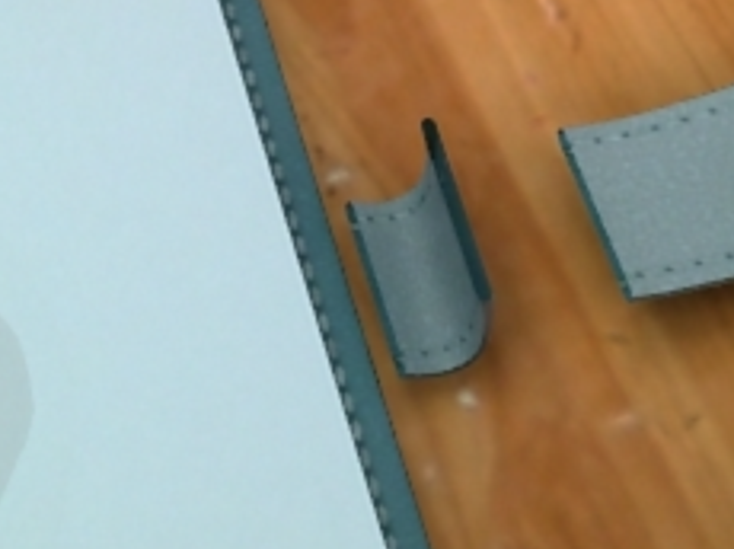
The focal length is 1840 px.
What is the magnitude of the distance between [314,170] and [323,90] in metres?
0.01

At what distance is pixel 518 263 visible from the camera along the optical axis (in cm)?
20.0

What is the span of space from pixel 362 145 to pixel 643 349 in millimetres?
38

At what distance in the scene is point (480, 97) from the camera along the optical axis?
0.21 m

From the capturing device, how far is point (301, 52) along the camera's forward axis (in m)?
0.21

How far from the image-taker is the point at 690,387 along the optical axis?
0.19 m

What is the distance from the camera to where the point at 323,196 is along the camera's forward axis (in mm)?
203

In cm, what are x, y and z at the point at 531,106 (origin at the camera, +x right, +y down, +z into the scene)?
(1.8, -1.9, 20.9)

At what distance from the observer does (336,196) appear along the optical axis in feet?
0.67

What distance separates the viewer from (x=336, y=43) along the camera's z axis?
21.2 cm

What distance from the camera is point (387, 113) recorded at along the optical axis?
0.21 metres

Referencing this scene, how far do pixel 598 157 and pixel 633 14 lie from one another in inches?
1.08

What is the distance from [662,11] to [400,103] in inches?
1.28

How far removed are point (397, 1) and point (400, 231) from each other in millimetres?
32

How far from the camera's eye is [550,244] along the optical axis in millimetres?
201

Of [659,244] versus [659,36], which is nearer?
[659,244]

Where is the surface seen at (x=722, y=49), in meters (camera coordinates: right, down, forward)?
(0.040, -0.025, 0.213)

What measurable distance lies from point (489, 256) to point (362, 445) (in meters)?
0.03

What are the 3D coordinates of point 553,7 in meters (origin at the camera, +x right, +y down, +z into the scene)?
(0.021, -0.031, 0.215)
